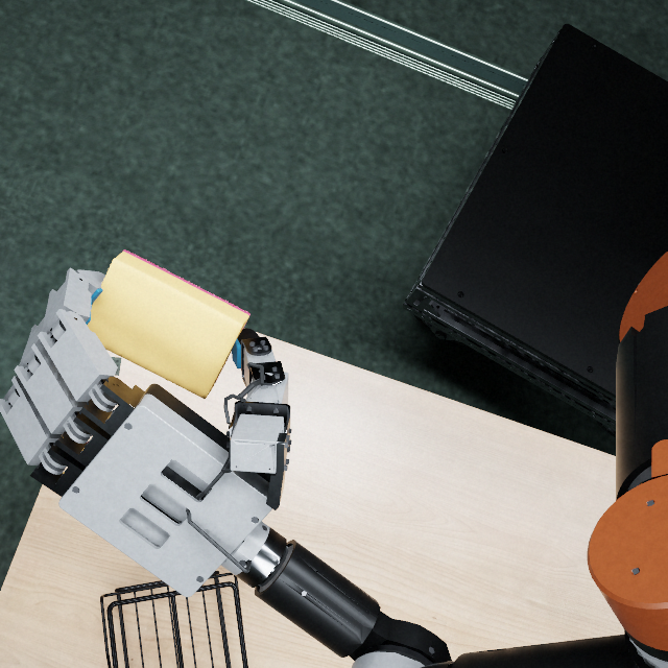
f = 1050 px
Query: Checking: how far is the point at <96, 290> from the black wire rack at <140, 588>?
Result: Approx. 43.3 cm
Query: What is the depth value of the black wire rack at <140, 588>?
Result: Approx. 109.1 cm
Query: Can you tell me which is farther away, the point at <21, 648> or the point at <58, 404>?
Result: The point at <21, 648>
Query: How far into the scene is the point at <242, 21>, counting from the camera?
Result: Approx. 204.1 cm
